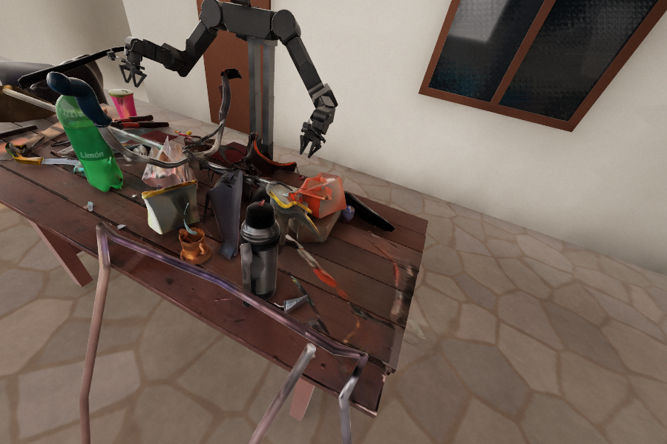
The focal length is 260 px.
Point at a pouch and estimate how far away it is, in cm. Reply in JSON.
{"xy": [159, 201], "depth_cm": 74.0}
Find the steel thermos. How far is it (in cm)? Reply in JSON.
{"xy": [256, 270], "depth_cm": 60.0}
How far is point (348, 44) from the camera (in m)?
2.38
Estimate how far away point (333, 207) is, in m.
0.87
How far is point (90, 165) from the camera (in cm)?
84.9
